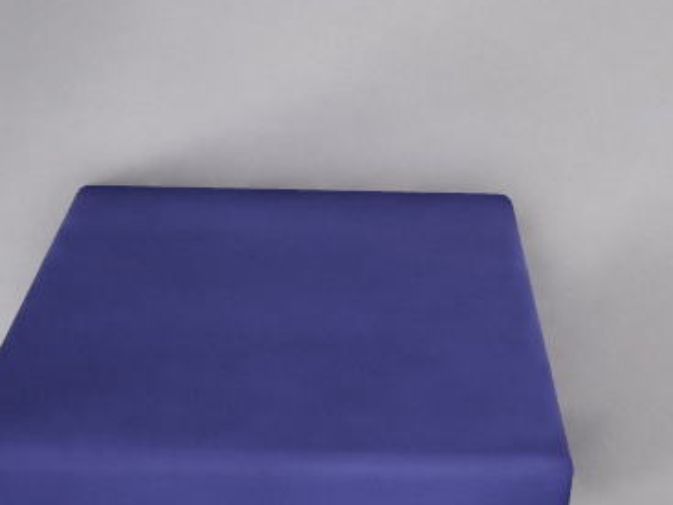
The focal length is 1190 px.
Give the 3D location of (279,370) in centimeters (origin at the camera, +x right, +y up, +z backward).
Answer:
(-0.6, -1.2, -12.4)

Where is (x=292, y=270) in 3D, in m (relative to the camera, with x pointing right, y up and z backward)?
(-0.005, -0.002, -0.142)

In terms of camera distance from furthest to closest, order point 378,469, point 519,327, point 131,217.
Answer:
point 131,217, point 519,327, point 378,469

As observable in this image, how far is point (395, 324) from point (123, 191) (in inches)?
1.89

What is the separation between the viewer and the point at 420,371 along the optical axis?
12.4cm

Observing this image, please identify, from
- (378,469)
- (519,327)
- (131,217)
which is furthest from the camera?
(131,217)

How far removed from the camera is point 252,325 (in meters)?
0.13

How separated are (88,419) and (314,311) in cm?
3.0

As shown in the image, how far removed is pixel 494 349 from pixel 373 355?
1.3cm

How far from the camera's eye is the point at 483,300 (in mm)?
137

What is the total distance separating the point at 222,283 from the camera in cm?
14.0

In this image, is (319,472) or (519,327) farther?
(519,327)

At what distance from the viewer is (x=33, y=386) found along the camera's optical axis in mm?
121

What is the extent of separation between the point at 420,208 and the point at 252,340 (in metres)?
0.04

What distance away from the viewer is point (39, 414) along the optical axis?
11.7cm

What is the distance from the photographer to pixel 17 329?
0.13 m

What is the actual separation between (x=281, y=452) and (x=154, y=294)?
1.29 inches

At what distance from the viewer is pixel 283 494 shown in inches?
4.45

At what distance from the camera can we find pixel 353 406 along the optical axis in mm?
119

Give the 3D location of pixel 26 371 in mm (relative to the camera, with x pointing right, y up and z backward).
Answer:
(-32, -12, -123)

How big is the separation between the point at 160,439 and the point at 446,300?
3.9 cm

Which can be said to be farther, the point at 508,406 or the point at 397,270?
the point at 397,270

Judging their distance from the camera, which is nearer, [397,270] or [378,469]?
[378,469]
